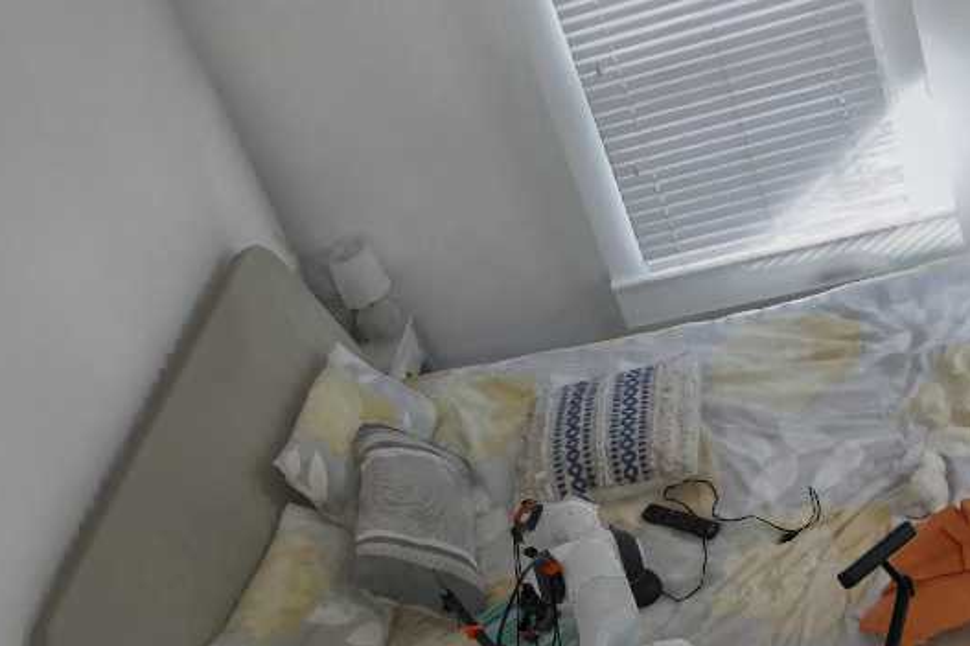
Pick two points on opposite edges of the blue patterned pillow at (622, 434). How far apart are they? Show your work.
Real span ≈ 47.3 cm
Edge pixels: (519, 459), (699, 417)
Span in the image = sqrt((699 - 519)^2 + (459 - 417)^2) = 185 px
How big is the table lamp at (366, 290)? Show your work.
Real span ≈ 33.3 cm
Edge pixels: (342, 243), (389, 336)
Span in the image = sqrt((389 - 342)^2 + (336 - 243)^2) = 104 px
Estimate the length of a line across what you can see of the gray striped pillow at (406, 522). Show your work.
Real span ≈ 30.3 cm
Edge pixels: (355, 520), (474, 525)
Span in the image = sqrt((474 - 355)^2 + (525 - 520)^2) = 119 px
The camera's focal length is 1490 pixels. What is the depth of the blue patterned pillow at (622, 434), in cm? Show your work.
Depth = focal length * real span / span in the image = 1490 * 47.3 / 185 = 381.0 cm
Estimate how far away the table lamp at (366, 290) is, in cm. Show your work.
Depth = focal length * real span / span in the image = 1490 * 33.3 / 104 = 477.1 cm
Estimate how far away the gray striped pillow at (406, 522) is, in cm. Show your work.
Depth = focal length * real span / span in the image = 1490 * 30.3 / 119 = 379.4 cm
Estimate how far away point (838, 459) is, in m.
3.533
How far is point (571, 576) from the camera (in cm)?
269.6
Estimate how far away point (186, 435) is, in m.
3.643
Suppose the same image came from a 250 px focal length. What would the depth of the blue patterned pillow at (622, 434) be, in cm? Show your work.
Depth = focal length * real span / span in the image = 250 * 47.3 / 185 = 63.9 cm
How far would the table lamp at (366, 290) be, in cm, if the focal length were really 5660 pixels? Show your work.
Depth = focal length * real span / span in the image = 5660 * 33.3 / 104 = 1812.3 cm
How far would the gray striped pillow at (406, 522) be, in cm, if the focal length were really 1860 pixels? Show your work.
Depth = focal length * real span / span in the image = 1860 * 30.3 / 119 = 473.6 cm
